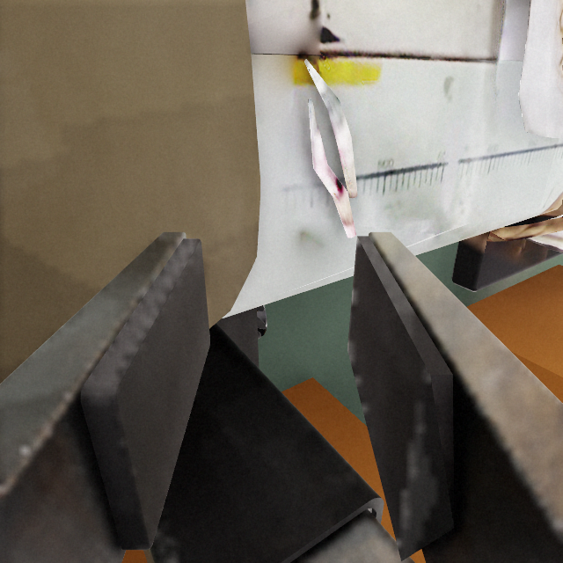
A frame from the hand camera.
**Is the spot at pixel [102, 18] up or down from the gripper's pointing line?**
up

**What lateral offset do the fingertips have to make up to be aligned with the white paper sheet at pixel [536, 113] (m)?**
right 0.16 metres

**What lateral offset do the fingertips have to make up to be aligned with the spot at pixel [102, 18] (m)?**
left 0.06 metres

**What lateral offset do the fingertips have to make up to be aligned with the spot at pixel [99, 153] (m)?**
left 0.06 metres

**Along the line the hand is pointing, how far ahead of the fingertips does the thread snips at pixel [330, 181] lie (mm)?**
124 millimetres

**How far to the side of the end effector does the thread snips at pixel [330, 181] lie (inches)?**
right 1 inch

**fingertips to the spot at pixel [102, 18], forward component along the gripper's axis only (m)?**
0.08 metres

